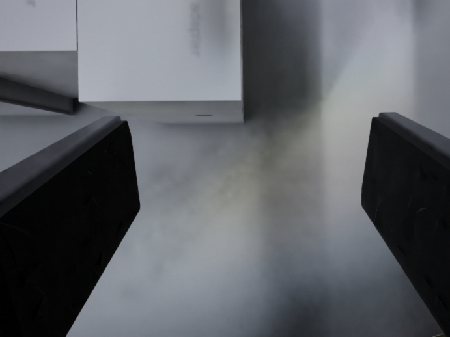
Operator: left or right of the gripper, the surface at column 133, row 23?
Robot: left
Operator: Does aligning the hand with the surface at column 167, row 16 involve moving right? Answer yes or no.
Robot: no
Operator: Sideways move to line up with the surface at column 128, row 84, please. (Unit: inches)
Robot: 1.3 in to the left
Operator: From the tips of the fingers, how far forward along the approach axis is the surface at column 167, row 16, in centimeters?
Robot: 2.1 cm
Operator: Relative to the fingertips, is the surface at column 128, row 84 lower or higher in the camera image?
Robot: higher
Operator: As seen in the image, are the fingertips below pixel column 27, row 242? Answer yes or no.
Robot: no
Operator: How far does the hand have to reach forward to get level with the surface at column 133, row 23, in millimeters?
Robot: 20 mm
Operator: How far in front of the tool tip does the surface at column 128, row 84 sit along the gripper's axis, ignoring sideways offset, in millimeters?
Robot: 14 mm
